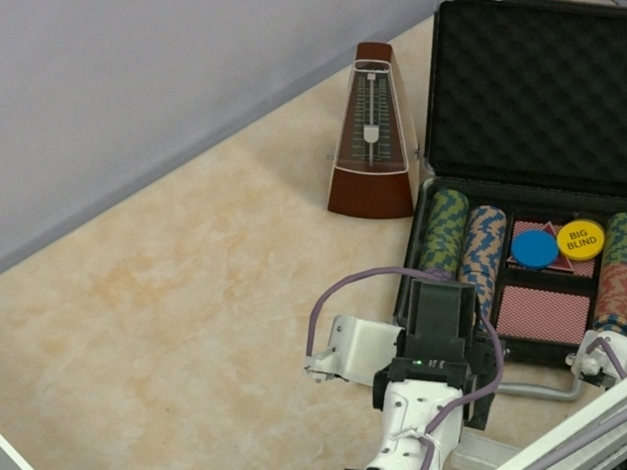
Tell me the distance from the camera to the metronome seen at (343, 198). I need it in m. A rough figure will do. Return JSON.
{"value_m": 2.9}
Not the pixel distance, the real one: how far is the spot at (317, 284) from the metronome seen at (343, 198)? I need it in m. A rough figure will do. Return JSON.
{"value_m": 0.1}
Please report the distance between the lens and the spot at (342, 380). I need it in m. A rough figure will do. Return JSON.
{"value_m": 2.7}
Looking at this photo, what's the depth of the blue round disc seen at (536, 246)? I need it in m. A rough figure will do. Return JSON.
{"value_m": 2.8}
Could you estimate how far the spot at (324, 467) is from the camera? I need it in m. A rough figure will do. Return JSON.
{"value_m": 2.7}
